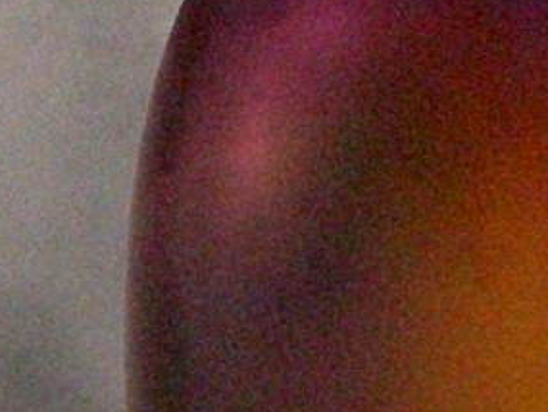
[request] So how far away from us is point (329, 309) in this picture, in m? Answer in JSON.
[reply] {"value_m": 0.084}
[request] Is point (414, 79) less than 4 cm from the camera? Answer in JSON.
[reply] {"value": false}
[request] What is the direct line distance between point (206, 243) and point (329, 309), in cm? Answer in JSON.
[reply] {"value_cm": 1.0}
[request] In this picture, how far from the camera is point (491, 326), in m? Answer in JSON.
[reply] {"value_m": 0.082}
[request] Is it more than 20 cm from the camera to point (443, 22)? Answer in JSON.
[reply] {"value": false}
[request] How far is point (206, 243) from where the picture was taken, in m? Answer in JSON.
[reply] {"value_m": 0.088}
